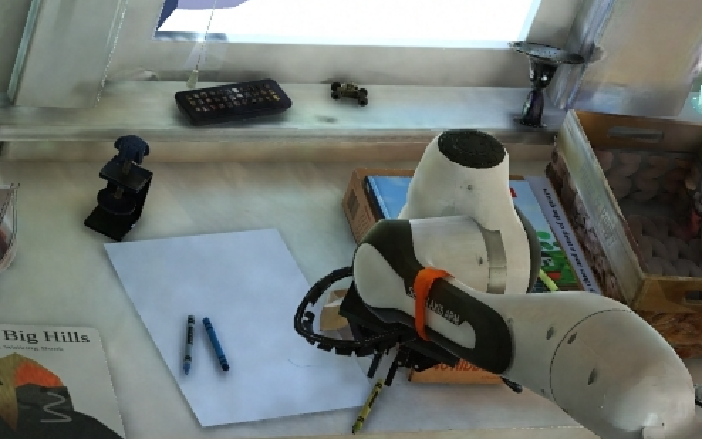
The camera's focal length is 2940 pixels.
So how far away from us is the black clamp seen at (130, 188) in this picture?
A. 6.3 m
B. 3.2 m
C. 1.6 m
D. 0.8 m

B. 3.2 m

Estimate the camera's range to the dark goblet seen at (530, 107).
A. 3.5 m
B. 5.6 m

A. 3.5 m

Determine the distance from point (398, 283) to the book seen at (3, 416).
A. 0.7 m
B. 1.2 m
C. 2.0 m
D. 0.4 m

D. 0.4 m

